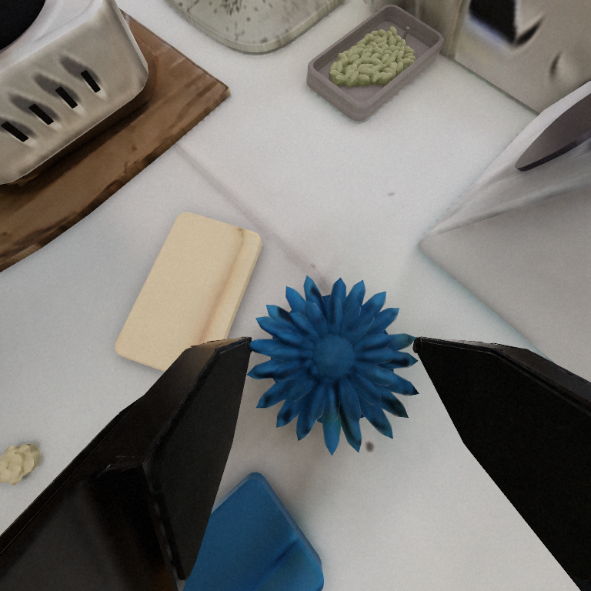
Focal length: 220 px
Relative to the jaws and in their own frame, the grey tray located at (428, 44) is 4 inches right, 7 inches up and 6 inches forward.
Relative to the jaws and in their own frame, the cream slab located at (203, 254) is 3 inches left, 1 inch up and 2 inches forward.
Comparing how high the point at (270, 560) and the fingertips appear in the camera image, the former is lower.
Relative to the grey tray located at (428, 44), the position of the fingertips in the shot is lower.
